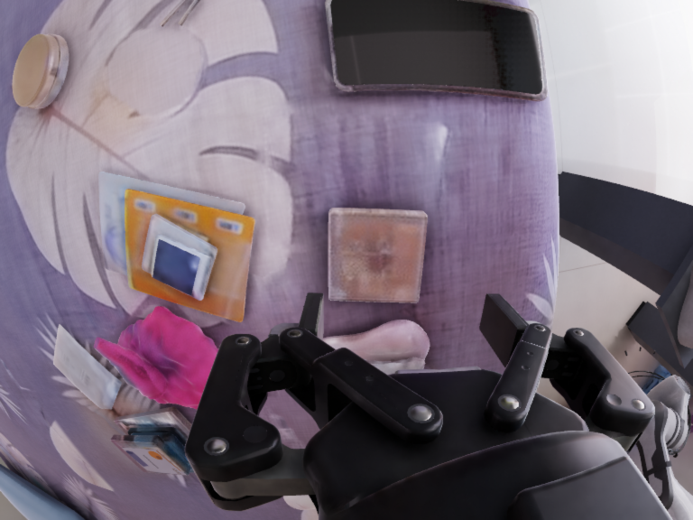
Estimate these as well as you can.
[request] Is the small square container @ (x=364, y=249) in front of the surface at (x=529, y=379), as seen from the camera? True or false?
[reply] False.
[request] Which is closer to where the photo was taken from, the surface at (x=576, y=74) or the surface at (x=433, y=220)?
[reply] It's the surface at (x=433, y=220).
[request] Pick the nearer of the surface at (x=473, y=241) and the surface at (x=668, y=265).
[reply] Pretty sure it's the surface at (x=473, y=241).
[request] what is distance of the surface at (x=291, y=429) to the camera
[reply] 0.313 metres from the camera.
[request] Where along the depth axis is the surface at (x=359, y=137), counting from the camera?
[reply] Looks like 0.211 metres.
